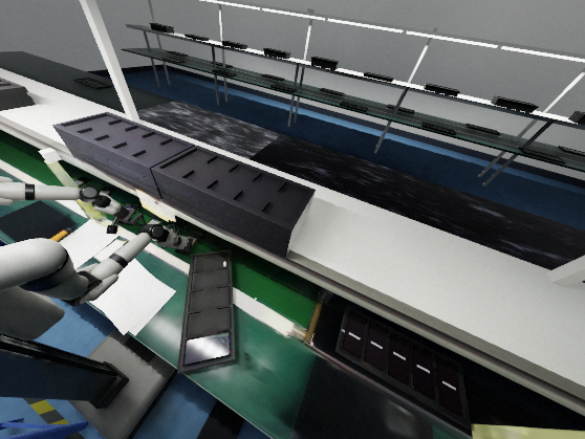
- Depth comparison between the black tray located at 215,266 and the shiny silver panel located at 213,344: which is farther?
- the black tray
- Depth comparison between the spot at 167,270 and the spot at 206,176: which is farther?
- the spot at 167,270
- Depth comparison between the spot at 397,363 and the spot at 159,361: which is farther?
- the spot at 159,361
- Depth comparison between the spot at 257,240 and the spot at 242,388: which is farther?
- the spot at 242,388
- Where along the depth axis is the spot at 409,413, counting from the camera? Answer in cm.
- 77.7 cm
